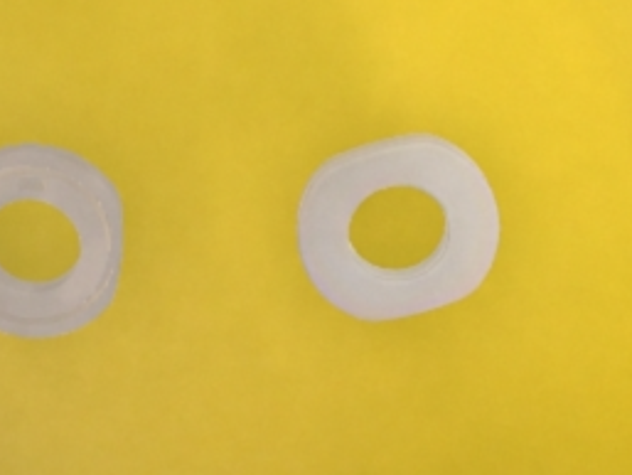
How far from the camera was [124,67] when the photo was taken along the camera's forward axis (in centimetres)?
18.0

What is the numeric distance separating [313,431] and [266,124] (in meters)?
0.047

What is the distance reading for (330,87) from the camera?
0.596 feet

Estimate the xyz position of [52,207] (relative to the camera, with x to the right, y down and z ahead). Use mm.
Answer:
(-36, -4, 186)

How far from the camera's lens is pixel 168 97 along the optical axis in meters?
0.181

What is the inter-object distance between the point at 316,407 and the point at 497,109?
50 mm

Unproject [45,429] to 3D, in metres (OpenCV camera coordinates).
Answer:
(-0.039, 0.028, 0.199)

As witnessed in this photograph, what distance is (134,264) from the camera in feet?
0.623

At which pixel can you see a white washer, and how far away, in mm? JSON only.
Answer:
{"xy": [458, 203], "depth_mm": 184}

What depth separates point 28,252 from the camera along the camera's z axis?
18.9 centimetres

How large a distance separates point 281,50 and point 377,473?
0.213ft

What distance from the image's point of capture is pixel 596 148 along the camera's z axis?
0.611 ft

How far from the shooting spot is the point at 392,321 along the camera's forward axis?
194 millimetres

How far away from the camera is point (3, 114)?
181 mm
